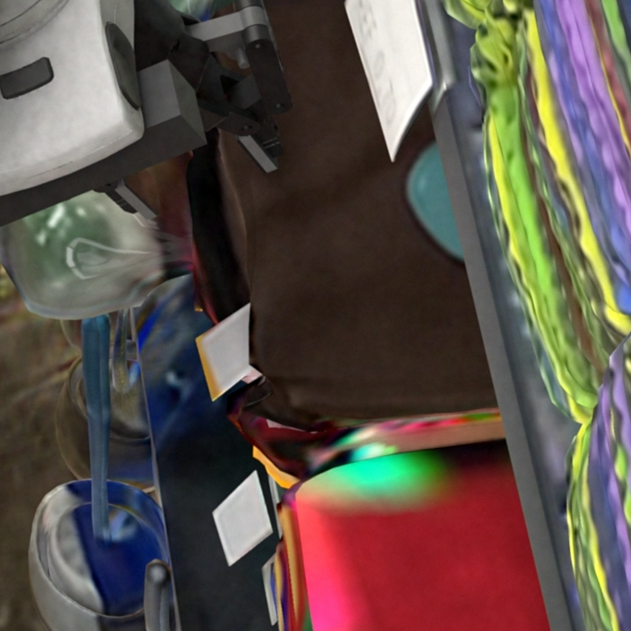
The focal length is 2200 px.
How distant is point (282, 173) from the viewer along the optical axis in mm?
1009

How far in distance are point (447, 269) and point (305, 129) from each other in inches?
3.81

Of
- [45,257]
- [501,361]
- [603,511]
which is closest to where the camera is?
[603,511]

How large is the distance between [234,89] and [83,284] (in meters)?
0.181

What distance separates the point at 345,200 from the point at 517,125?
0.850ft

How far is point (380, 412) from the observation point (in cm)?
95.6

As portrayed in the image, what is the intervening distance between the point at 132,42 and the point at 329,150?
0.208m

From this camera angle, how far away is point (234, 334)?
3.260ft

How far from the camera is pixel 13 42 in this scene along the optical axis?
80.3 cm

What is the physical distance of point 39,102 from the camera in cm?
79.9

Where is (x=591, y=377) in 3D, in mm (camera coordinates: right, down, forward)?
(88, 20, 700)

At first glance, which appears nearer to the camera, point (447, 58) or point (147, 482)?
point (447, 58)

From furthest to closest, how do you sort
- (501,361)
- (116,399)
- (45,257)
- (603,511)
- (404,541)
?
(116,399)
(45,257)
(404,541)
(501,361)
(603,511)

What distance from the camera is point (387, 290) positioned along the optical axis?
3.229 ft

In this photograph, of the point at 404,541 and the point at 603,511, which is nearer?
the point at 603,511

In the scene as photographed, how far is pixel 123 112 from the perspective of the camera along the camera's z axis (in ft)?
2.600

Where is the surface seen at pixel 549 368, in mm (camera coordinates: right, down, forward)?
(77, 18, 728)

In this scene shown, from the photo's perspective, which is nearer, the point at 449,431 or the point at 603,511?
the point at 603,511

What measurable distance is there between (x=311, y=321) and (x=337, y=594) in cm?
12.1

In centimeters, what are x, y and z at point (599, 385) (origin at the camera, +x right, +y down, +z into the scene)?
(9.0, 2.2, 69.9)

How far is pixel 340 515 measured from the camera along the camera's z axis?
98.4 centimetres

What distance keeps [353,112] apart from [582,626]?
38.2cm

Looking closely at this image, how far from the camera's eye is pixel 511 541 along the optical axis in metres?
0.979
